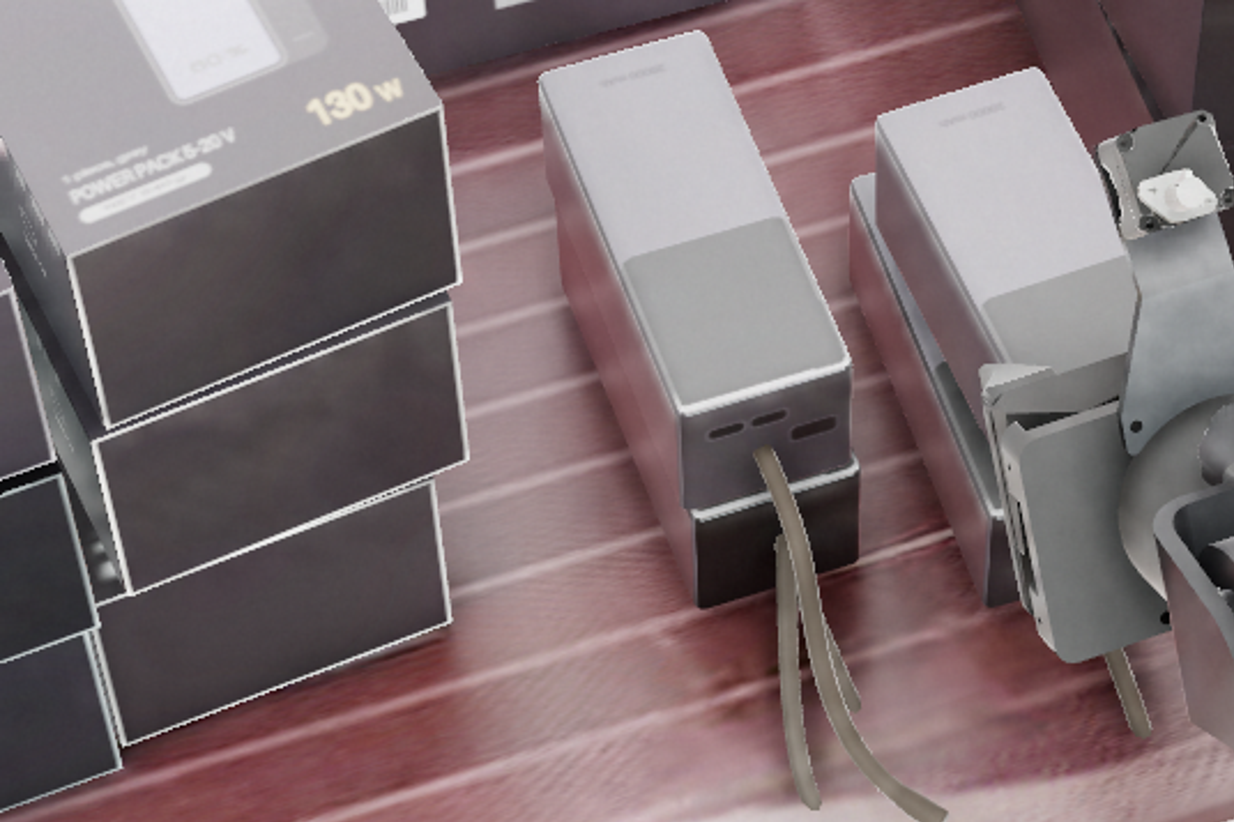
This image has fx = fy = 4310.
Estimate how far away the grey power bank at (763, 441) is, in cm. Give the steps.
True size ≈ 5.5 cm
Edge pixels: (670, 480), (851, 406)
Size in the image = √((851 - 670)² + (480 - 406)²) = 196 px
Depth = focal length × true size / size in the image = 4310 × 5.5 / 196 = 120.9 cm
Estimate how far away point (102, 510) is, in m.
1.14
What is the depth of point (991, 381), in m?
1.12
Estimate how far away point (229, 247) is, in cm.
107.4
